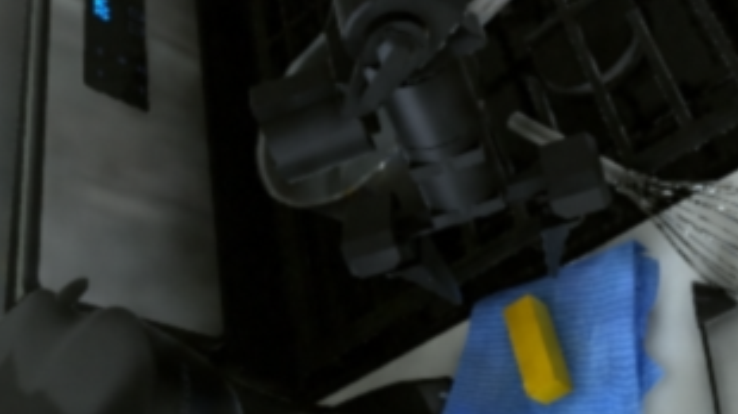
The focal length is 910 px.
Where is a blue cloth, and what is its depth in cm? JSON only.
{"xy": [622, 298], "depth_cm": 69.6}
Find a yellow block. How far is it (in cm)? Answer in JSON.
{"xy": [553, 372], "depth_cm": 69.0}
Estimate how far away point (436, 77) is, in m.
0.540
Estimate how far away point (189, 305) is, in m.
0.788
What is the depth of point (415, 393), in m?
0.742
